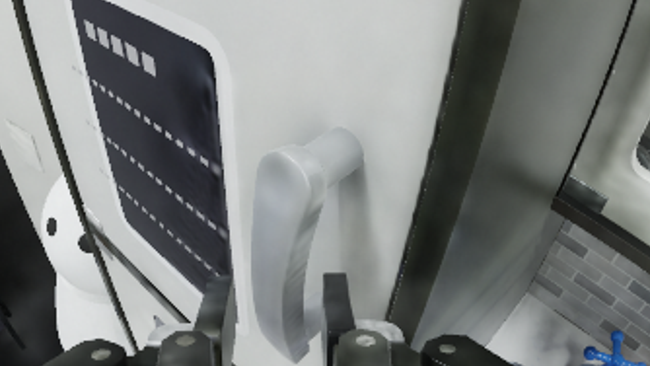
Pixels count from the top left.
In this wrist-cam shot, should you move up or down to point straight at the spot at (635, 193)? up
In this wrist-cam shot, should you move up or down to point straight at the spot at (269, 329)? down
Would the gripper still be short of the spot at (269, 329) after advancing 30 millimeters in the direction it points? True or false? False.
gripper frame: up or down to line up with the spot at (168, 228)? down
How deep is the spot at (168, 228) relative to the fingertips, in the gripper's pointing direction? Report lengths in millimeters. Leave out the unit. 129
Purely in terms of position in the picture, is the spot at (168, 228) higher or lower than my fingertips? Higher.
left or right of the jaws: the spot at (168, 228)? left
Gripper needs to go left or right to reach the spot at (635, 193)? right
